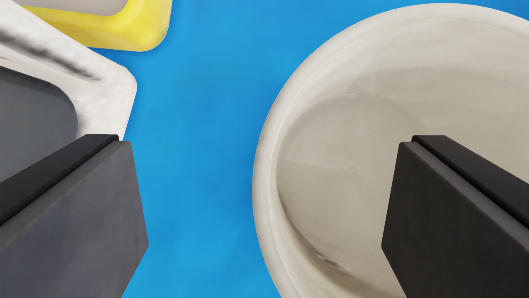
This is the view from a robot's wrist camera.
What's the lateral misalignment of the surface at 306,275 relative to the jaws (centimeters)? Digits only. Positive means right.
1.1
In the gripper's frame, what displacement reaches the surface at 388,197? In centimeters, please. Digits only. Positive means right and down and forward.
[6.0, 4.3, 7.2]
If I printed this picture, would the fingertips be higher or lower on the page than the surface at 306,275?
higher
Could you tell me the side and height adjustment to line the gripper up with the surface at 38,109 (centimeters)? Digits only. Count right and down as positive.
[-9.6, -0.2]
